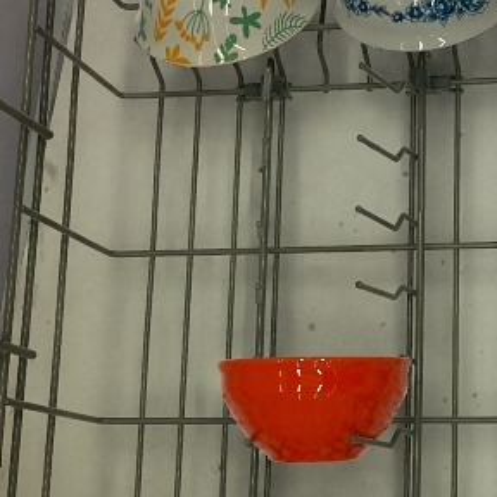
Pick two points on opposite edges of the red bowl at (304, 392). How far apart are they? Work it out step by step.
Real size ≈ 9.6 cm
Edge pixels: (227, 408), (398, 408)
Size in pixels = 398 − 227 = 171 px
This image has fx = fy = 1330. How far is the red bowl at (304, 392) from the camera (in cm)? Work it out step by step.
Depth = focal length × real size ÷ size in pixels = 1330 × 9.6 ÷ 171 = 74.7 cm
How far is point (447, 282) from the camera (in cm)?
86.4
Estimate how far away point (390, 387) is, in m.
0.74
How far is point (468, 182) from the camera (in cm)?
87.7
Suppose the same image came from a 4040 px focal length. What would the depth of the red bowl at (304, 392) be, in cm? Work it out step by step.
Depth = focal length × real size ÷ size in pixels = 4040 × 9.6 ÷ 171 = 226.8 cm
